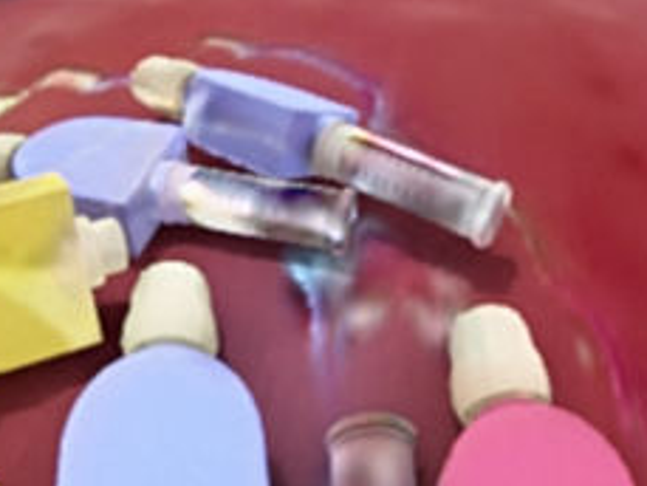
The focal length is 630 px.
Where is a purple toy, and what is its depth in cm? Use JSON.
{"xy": [122, 168], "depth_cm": 22.1}
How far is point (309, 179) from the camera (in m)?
0.258
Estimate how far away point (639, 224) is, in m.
0.237
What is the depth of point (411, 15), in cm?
38.5
